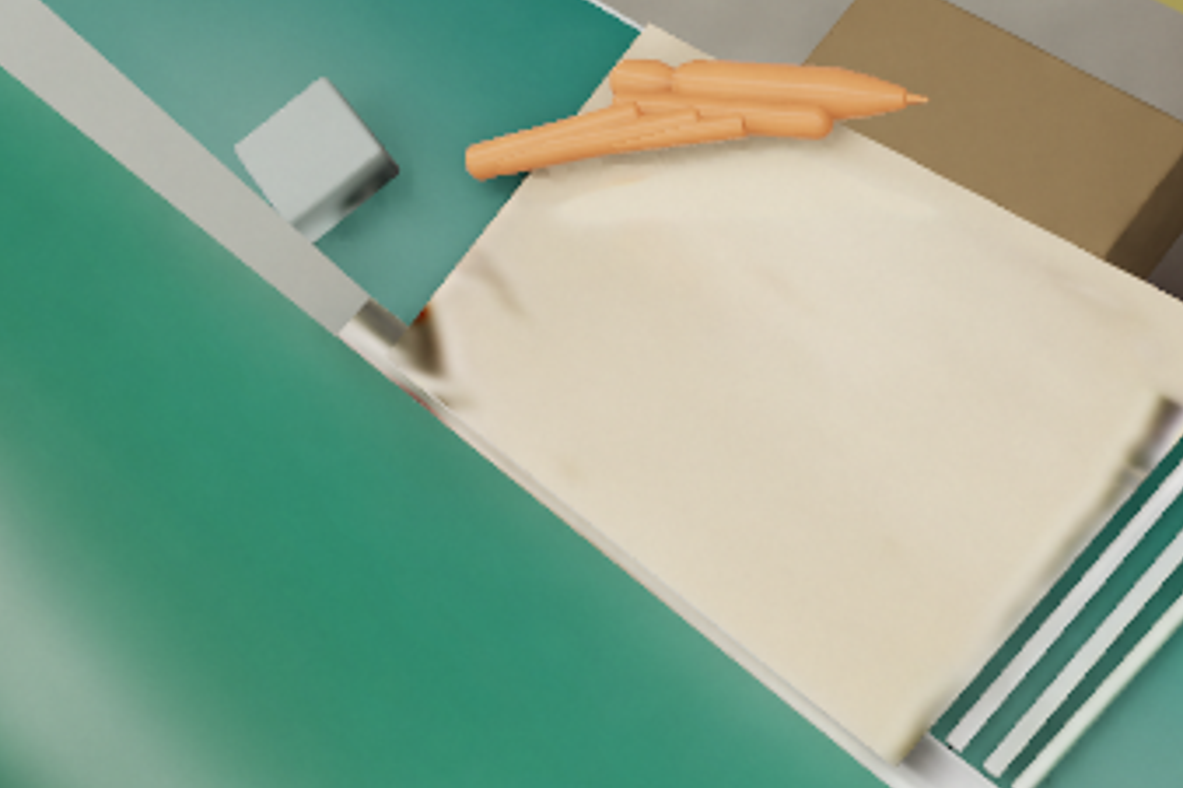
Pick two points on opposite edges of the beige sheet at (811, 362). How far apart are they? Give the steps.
Real size ≈ 34.3 cm
Edges: (647, 567), (955, 184)
Size in the image = sqrt((955 - 647)^2 + (567 - 184)^2) = 491 px
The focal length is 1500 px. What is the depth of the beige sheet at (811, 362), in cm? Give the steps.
Depth = focal length * real size / size in the image = 1500 * 34.3 / 491 = 104.8 cm
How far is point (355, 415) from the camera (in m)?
1.118
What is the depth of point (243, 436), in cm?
113.7
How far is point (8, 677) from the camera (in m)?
1.108
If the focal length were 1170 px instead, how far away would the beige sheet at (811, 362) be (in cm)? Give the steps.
Depth = focal length * real size / size in the image = 1170 * 34.3 / 491 = 81.7 cm
